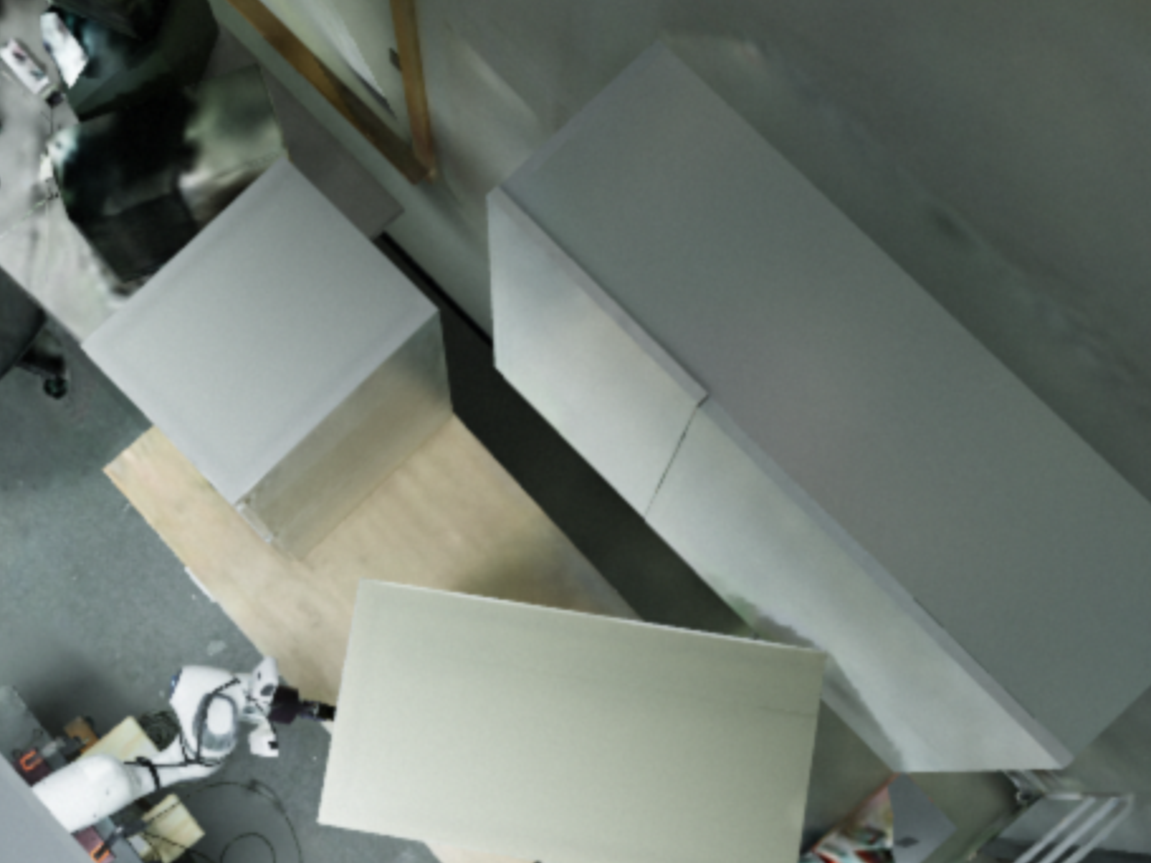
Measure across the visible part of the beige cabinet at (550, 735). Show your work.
Physical size ≈ 71.3 cm
Edge pixels: (339, 700), (809, 778)
Apparent size = √((809 − 339)² + (778 − 700)²) = 476 px
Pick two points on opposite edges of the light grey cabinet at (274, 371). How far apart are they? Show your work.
Physical size ≈ 47.0 cm
Edge pixels: (185, 457), (392, 261)
Apparent size = √((392 − 185)² + (457 − 261)²) = 285 px
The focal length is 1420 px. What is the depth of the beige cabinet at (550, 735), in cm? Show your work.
Distance = focal length × physical size / apparent size = 1420 × 71.3 / 476 = 212.7 cm
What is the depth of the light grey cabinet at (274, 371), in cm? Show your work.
Distance = focal length × physical size / apparent size = 1420 × 47.0 / 285 = 234.2 cm
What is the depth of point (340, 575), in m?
2.981
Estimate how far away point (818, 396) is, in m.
1.735
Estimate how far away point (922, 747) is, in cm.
212.7
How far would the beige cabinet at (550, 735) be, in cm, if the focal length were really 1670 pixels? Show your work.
Distance = focal length × physical size / apparent size = 1670 × 71.3 / 476 = 250.1 cm
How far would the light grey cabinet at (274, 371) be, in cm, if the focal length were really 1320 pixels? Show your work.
Distance = focal length × physical size / apparent size = 1320 × 47.0 / 285 = 217.7 cm
